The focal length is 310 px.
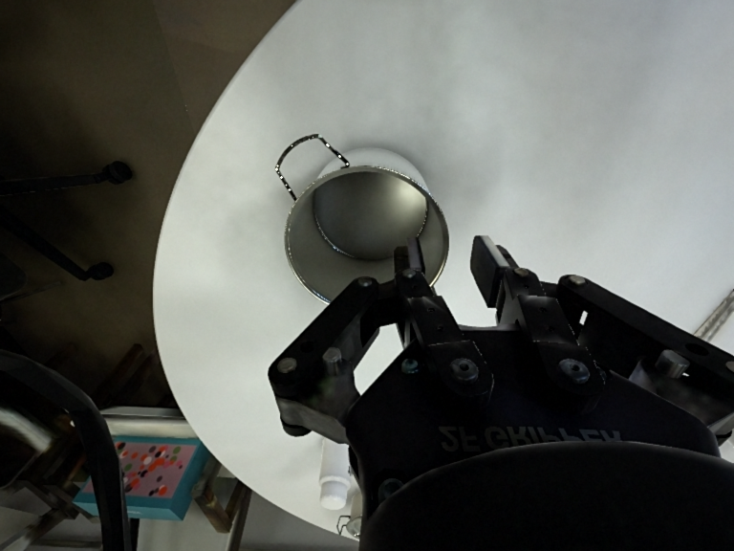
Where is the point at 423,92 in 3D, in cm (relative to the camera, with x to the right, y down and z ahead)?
(3.6, -11.5, 19.5)

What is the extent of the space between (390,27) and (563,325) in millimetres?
186

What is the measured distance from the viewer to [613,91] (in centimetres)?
19.0

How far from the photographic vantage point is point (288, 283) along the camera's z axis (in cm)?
27.6

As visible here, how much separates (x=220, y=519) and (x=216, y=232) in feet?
3.459

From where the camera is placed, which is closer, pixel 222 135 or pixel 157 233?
pixel 222 135

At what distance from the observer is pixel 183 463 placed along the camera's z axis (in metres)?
0.875

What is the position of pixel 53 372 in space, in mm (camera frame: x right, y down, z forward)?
(-89, 27, 87)

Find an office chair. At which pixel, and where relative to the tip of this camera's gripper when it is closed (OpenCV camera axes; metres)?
(28, 185), offset (-0.991, -0.240, 0.696)

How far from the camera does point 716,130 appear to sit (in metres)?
0.199

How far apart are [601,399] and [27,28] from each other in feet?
4.414

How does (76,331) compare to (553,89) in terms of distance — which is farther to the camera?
(76,331)

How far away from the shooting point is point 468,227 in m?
0.241

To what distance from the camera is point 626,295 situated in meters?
0.267

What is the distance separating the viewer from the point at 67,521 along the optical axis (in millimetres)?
1273

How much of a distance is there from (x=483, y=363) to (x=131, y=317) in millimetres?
1598

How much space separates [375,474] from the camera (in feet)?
0.212
